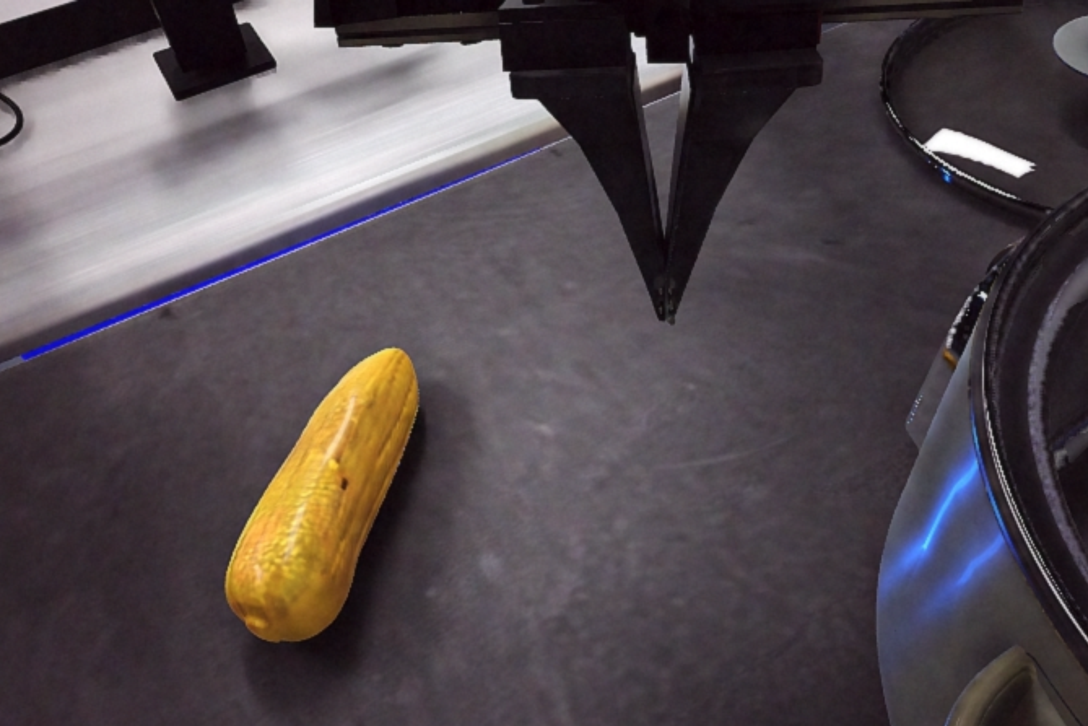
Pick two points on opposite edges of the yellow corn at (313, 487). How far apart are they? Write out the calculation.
Physical size ~ 3.9 cm
Opposite edges: (278, 473), (378, 512)
Size in pixels = sqrt((378 - 278)**2 + (512 - 473)**2) = 107 px
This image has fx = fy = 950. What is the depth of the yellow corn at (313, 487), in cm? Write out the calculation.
Distance from the camera = focal length * physical size / size in pixels = 950 * 3.9 / 107 = 34.6 cm
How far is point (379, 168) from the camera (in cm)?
52.5
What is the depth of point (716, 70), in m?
0.214
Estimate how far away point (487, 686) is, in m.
0.316
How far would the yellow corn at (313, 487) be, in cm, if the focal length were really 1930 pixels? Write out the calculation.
Distance from the camera = focal length * physical size / size in pixels = 1930 * 3.9 / 107 = 70.3 cm
